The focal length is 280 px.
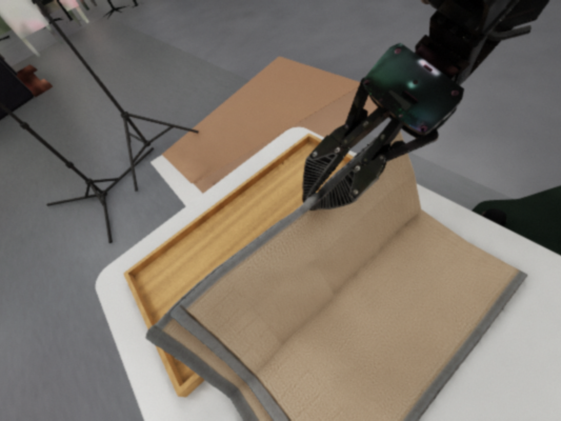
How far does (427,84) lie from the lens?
0.249 metres

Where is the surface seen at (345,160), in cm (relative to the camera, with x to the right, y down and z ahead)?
(13.8, -10.6, 60.4)

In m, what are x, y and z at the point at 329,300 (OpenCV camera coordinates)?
(0.073, 0.135, 0.423)

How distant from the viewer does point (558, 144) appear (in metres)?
1.435

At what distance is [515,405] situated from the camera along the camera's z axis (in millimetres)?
335

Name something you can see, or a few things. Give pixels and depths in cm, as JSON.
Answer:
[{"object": "tripod", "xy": [125, 118], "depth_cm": 186.3}, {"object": "wooden tray", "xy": [156, 253], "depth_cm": 55.2}]

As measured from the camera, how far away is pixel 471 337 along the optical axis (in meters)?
0.376

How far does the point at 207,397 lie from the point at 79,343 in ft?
4.515

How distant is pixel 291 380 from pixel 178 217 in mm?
410

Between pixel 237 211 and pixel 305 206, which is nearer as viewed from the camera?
pixel 305 206

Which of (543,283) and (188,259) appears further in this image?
(188,259)

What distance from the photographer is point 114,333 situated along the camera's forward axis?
49.2cm

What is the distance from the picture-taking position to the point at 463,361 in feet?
1.203

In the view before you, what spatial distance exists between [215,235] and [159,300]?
6.17 inches

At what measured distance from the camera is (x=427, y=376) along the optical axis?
1.182ft

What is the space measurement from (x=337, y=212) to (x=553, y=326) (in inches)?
12.13

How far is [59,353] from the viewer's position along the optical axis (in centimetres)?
135.6

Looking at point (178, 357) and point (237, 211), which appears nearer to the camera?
point (178, 357)
